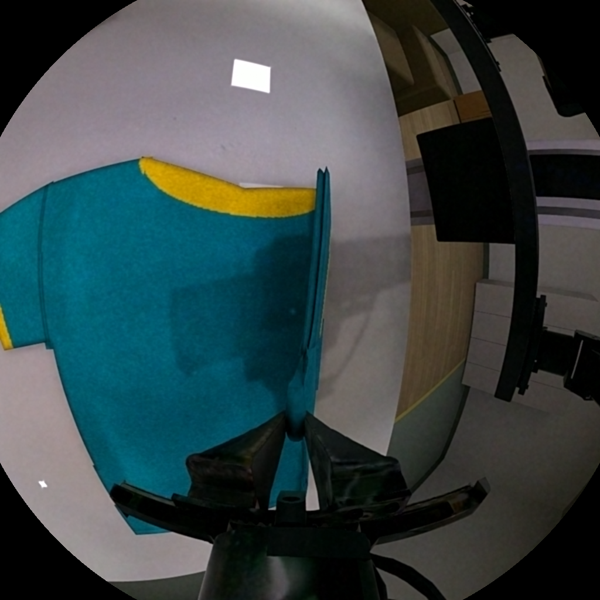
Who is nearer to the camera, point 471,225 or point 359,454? Point 359,454.
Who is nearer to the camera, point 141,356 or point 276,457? Point 276,457.
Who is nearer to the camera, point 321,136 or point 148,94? Point 148,94.
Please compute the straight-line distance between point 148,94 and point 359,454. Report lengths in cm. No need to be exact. About 28 cm.
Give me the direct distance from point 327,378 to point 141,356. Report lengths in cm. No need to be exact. About 20 cm.
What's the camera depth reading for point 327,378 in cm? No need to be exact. About 26 cm.
